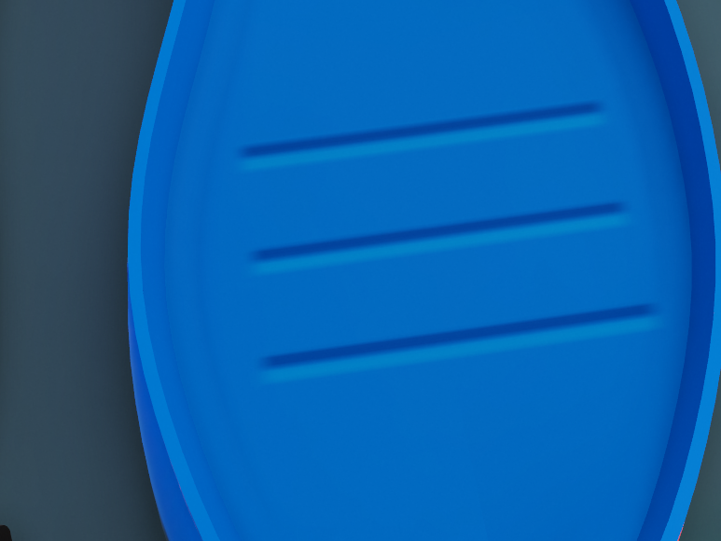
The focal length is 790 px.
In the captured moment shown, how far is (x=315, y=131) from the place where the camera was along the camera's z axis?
126 mm

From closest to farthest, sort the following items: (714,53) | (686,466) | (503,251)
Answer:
(686,466), (503,251), (714,53)

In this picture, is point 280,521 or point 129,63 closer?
point 280,521

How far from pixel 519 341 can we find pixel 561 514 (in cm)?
2.5

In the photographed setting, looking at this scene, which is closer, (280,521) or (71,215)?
(280,521)

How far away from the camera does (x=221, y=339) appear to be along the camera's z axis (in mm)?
117

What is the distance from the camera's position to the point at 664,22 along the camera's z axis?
0.123 metres

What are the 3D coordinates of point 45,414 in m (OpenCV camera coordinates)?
(-0.051, 0.023, 0.128)

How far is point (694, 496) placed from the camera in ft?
0.405

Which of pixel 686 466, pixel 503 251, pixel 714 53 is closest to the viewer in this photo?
pixel 686 466

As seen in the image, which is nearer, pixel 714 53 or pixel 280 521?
pixel 280 521

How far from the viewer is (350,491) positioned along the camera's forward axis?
0.106 meters

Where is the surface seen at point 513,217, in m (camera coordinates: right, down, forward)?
(0.024, -0.008, 0.123)

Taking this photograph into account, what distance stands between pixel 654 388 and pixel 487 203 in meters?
0.037

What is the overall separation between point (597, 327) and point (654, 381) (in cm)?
1.1

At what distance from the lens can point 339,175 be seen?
4.92 inches

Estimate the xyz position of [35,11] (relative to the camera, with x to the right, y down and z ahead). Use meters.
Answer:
(-0.063, -0.050, 0.154)

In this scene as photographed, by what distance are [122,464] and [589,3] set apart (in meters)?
0.107

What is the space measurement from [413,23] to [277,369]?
6.1 centimetres

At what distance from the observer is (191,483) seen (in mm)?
100

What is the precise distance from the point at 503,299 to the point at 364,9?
0.053m

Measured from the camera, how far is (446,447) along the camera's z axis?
4.29 inches

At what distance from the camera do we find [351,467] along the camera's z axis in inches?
4.24
